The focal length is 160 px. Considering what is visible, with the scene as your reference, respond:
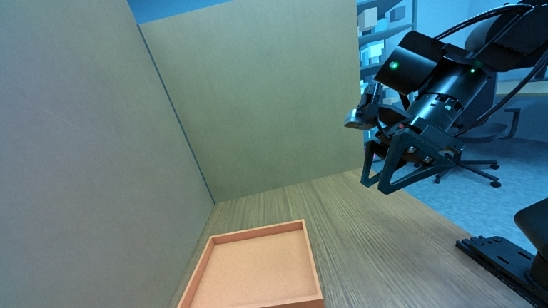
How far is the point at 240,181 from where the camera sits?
0.789 m

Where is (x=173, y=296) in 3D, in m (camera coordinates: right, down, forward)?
(-0.272, 0.385, 0.431)

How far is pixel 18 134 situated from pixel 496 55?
0.647 meters

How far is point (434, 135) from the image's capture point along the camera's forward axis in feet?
0.637

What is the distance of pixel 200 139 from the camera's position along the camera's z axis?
2.330 feet

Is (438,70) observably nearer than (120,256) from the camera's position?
Yes

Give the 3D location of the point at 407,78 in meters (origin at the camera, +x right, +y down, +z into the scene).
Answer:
(0.197, -0.111, 0.236)

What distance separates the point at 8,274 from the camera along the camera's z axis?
207 mm

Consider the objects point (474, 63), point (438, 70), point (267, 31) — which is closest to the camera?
point (474, 63)

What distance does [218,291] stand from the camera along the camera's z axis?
0.413 metres

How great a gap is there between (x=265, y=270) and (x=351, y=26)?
0.887 meters

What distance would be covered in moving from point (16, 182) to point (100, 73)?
29.2 centimetres

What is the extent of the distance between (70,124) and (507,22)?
665 mm

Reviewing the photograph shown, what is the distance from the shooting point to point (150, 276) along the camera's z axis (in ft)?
1.287

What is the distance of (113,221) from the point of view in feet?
1.119

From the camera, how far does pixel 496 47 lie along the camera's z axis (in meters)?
0.178

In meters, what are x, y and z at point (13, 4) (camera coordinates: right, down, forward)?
(-0.442, -0.254, 0.272)

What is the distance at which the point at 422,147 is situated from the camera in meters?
0.195

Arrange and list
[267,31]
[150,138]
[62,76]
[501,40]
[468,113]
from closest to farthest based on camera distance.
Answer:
[501,40], [62,76], [150,138], [267,31], [468,113]

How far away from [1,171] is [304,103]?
73.5 cm

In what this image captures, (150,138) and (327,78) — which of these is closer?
(150,138)

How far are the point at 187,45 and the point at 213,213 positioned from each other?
0.700 m

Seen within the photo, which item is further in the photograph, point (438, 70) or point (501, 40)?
point (438, 70)
